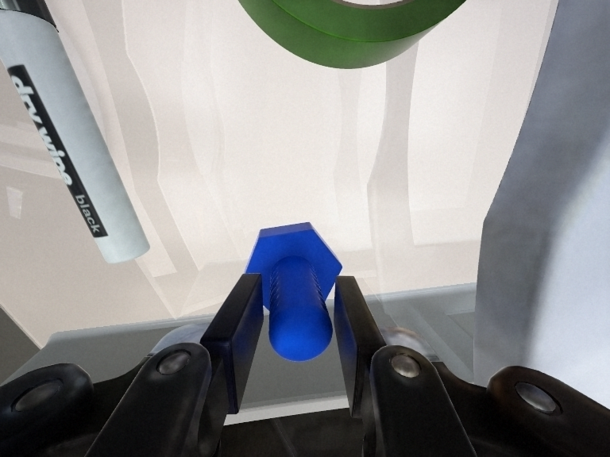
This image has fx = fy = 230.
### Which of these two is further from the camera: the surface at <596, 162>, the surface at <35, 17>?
surface at <35, 17>

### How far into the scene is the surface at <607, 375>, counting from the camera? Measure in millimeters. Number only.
62

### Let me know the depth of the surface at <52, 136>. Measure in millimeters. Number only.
81

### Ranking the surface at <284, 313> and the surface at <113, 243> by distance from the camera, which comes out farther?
surface at <113, 243>

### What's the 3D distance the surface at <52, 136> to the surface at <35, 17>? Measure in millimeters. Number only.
37

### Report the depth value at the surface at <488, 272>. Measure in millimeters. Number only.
60

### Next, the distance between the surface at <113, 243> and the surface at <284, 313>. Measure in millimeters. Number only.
81

